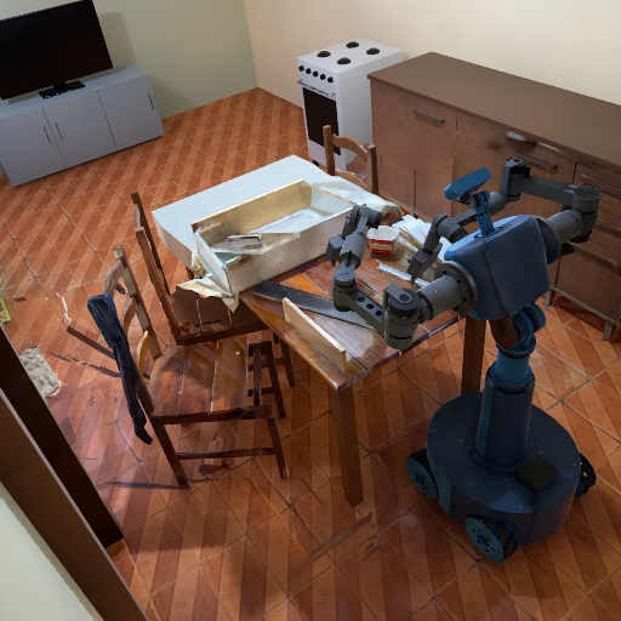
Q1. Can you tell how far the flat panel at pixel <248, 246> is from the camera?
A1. 2.19 meters.

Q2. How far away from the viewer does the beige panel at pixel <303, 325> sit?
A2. 2.05 meters.

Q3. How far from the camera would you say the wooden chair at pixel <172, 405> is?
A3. 2.35 meters.

